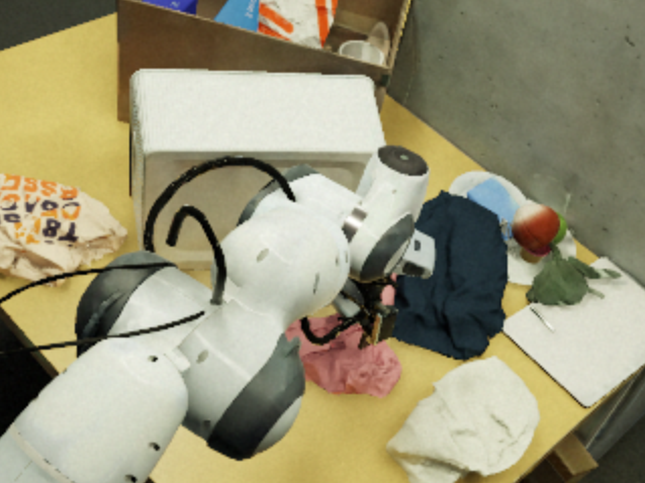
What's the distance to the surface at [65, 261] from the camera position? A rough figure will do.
1.5 m.
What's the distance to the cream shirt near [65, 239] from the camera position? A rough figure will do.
1.5 m.
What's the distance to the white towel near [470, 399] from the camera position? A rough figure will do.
1.4 m.
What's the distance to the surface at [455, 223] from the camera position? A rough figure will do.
1.6 m.
